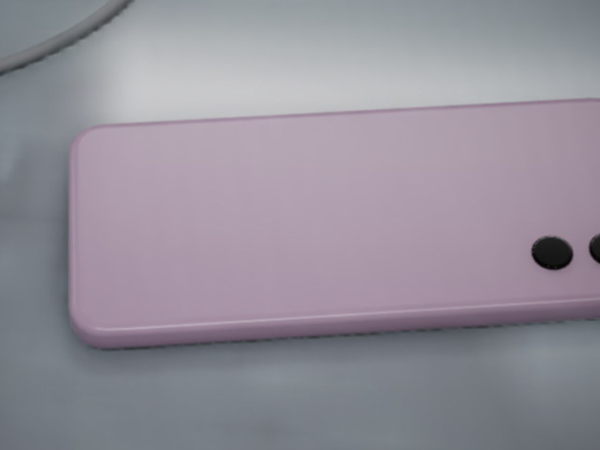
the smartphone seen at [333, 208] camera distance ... 44.4 centimetres
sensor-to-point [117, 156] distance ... 45.4 centimetres
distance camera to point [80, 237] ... 43.8 centimetres
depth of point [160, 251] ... 43.5 centimetres
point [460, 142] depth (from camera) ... 45.8 centimetres
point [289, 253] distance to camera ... 43.5 centimetres
